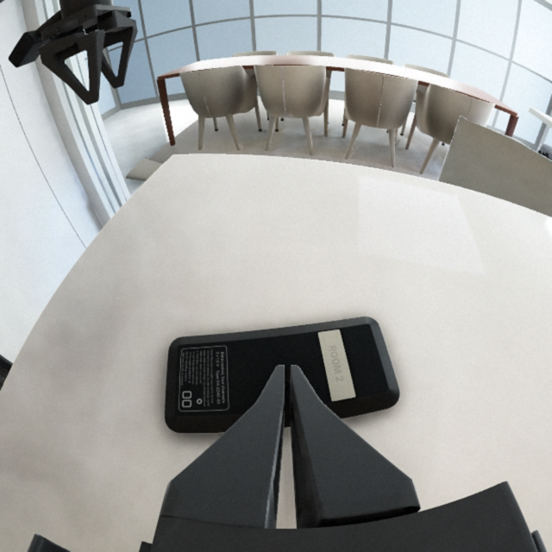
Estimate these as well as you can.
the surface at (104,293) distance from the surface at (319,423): 19.6 cm
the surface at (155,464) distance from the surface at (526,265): 33.9 cm
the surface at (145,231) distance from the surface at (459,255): 28.2 cm
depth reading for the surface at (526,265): 19.3 cm
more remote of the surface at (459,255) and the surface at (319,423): The surface at (459,255)
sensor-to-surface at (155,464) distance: 11.6 cm
